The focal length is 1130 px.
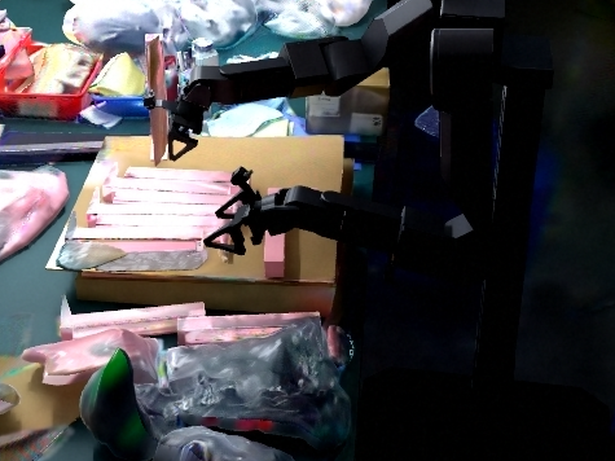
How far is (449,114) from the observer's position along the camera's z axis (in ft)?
6.36

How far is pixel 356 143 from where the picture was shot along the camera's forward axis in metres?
2.86

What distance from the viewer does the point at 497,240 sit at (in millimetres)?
2269

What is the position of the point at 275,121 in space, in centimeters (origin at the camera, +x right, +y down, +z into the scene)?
(-8.5, -28.6, 295.2)

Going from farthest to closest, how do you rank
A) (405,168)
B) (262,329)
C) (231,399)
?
1. (405,168)
2. (262,329)
3. (231,399)

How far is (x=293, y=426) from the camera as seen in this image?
76.99 inches

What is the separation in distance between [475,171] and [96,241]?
0.83 meters

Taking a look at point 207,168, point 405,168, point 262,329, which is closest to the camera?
point 262,329

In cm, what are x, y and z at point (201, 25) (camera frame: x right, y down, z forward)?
(-31.9, -61.4, 335.3)

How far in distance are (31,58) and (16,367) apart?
1305 millimetres

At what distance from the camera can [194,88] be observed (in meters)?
2.35

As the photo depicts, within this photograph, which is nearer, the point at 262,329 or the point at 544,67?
the point at 544,67

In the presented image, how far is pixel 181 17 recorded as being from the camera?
3344 millimetres

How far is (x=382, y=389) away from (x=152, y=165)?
2.703 feet

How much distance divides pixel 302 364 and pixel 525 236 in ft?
1.70

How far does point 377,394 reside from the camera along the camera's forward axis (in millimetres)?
2874

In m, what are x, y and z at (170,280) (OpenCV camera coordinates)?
(-0.275, 0.099, 2.276)

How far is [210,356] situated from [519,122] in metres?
0.73

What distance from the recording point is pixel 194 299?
2288 mm

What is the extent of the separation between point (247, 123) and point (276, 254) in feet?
2.46

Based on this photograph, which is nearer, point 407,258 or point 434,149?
point 407,258

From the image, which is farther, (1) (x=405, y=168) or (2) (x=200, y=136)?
(1) (x=405, y=168)

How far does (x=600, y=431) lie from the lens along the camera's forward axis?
2.77 metres
